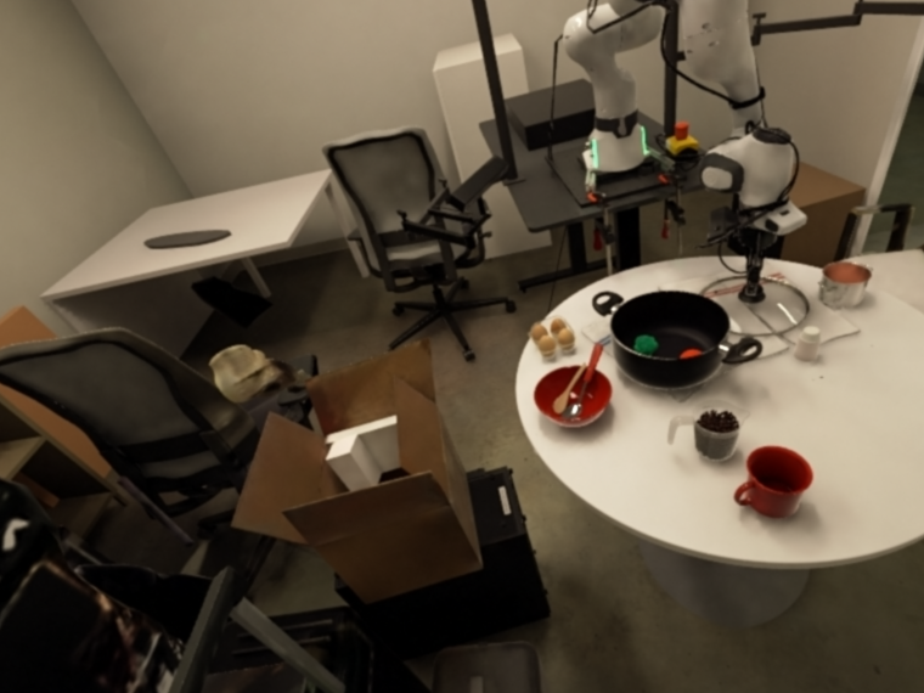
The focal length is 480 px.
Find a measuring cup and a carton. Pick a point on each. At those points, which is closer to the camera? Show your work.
Measuring cup: pixel (704, 438), depth ~ 83.3 cm
Carton: pixel (383, 477), depth ~ 116.0 cm
Depths: 83.3 < 116.0
Closer to the camera: measuring cup
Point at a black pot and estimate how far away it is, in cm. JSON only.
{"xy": [677, 325], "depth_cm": 114.4}
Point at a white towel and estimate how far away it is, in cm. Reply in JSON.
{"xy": [829, 322], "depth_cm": 106.7}
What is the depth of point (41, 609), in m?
0.96
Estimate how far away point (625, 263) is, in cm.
148.0
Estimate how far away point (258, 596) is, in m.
1.60
